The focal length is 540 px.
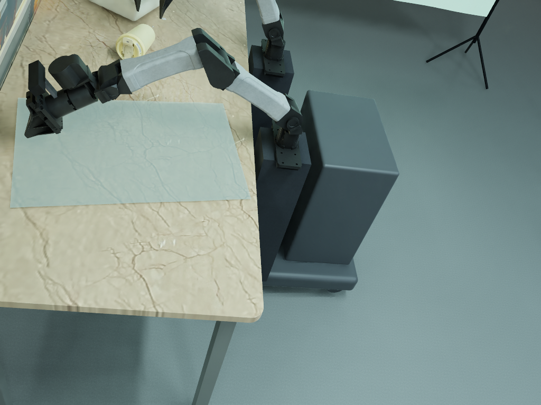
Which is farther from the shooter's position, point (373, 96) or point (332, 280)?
point (373, 96)

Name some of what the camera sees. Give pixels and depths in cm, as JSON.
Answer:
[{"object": "beige cup", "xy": [148, 31], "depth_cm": 169.8}]

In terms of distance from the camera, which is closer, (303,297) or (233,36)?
(233,36)

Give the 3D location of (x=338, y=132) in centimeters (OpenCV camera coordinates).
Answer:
(23.0, -23.7, 183.0)

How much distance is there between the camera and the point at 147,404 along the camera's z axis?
68.09 inches

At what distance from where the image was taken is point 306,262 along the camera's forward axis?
208.0 centimetres

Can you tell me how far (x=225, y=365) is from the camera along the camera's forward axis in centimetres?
187.6

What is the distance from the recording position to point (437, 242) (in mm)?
2514

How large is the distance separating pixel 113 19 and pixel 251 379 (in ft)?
4.279

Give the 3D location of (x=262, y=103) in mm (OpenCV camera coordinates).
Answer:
(-21, -256, 1408)

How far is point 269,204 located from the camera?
166.4cm

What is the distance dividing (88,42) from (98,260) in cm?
83.7

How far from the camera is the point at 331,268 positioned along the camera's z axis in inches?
82.28

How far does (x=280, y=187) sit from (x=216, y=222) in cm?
34.2

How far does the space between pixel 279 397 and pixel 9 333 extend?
36.21 inches

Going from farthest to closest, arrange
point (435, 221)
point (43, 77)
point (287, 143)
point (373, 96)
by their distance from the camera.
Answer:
point (373, 96) → point (435, 221) → point (287, 143) → point (43, 77)

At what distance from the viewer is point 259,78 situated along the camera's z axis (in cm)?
185.0

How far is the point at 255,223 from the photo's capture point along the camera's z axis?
53.25 inches
